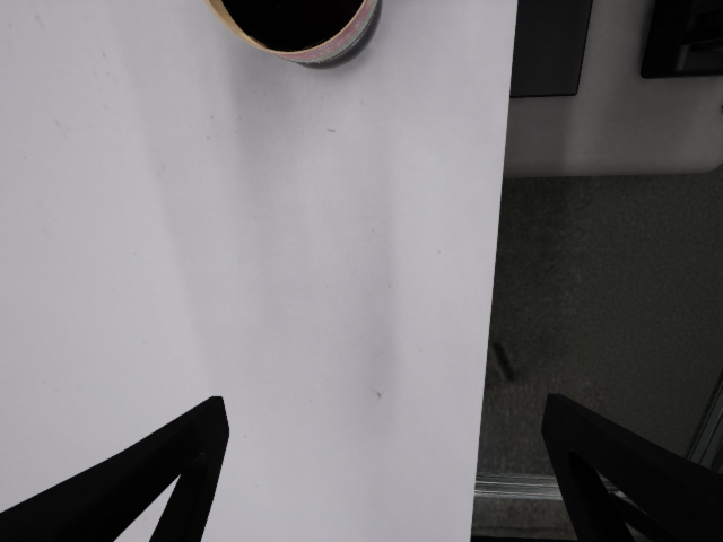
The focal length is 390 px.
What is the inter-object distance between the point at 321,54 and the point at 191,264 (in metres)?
0.186

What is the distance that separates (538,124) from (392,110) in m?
0.533

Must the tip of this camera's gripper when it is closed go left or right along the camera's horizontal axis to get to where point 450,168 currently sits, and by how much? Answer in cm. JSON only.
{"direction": "right", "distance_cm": 4.9}

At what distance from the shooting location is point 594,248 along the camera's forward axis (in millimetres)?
951

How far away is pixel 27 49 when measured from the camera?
230 mm

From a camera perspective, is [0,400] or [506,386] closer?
[0,400]

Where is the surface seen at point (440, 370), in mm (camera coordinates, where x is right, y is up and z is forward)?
(61, -78, 304)

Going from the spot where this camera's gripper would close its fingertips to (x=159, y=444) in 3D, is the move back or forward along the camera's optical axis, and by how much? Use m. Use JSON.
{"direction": "back", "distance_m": 0.031}

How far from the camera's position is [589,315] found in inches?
40.27

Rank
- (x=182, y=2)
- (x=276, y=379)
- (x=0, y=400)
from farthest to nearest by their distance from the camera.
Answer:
1. (x=0, y=400)
2. (x=276, y=379)
3. (x=182, y=2)

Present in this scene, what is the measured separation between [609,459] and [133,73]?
28.7cm

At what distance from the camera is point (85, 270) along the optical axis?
0.287m

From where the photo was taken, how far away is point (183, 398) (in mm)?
330

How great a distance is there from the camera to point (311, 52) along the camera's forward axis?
0.140m

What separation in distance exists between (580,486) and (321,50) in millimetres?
155

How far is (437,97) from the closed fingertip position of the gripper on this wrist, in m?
0.187

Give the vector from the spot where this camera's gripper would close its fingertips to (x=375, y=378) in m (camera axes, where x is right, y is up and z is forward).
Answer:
(0.005, -0.046, 0.200)

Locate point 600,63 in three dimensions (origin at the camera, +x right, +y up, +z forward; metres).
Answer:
(0.379, 0.329, 0.619)

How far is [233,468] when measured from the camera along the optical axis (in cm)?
36.1

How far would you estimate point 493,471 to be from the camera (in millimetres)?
1264

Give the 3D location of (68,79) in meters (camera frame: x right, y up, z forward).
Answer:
(-0.177, 0.116, 0.236)

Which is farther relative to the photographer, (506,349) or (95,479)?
(506,349)

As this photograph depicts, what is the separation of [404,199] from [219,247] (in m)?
0.133

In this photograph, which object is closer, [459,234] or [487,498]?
[459,234]

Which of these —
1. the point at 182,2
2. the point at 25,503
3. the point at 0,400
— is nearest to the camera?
the point at 25,503

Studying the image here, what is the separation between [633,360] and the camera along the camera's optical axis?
1.069 meters
